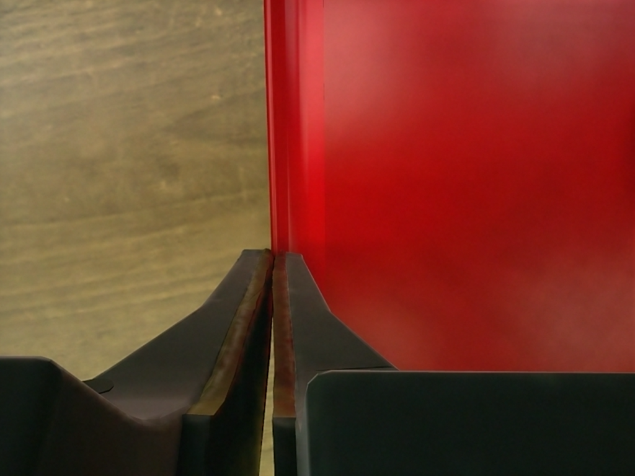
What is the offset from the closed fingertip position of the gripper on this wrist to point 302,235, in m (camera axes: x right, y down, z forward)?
(0.005, -0.001, 0.011)

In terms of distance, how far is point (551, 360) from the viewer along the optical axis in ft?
0.516

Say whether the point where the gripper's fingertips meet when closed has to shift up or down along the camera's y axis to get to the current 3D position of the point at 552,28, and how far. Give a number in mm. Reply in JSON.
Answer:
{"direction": "up", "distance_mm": 41}

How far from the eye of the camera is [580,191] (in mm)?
151

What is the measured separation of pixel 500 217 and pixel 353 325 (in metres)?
0.037

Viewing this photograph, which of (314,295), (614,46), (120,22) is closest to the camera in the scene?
(314,295)

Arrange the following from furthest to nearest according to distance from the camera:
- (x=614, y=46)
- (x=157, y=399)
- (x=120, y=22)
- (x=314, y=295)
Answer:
(x=120, y=22)
(x=614, y=46)
(x=314, y=295)
(x=157, y=399)

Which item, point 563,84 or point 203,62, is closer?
point 563,84

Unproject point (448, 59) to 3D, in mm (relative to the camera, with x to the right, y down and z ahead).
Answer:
(25, -35, 147)

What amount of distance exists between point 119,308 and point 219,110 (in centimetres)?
7.8

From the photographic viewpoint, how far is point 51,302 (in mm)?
267

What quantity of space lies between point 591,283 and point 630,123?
3.3 centimetres

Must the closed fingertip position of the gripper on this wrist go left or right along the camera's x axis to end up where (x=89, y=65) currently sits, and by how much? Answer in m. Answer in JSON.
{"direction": "left", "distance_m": 0.067}

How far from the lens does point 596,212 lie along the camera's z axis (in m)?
0.152

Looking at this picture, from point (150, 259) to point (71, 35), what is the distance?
0.259 feet

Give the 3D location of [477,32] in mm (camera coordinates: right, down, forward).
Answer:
(31, -40, 146)

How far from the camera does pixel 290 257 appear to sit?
142 mm

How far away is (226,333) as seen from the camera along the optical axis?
0.097 metres

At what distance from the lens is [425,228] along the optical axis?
153 millimetres

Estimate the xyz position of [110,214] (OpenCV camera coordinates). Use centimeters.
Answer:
(-7.1, -0.8, 26.1)

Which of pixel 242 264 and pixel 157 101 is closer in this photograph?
pixel 242 264

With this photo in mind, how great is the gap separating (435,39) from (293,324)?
7.2 cm

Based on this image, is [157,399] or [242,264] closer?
[157,399]

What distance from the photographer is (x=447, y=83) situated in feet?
0.486

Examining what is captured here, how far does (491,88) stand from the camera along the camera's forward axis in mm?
148

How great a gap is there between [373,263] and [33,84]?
0.507 ft

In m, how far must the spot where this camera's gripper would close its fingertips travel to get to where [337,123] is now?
0.027
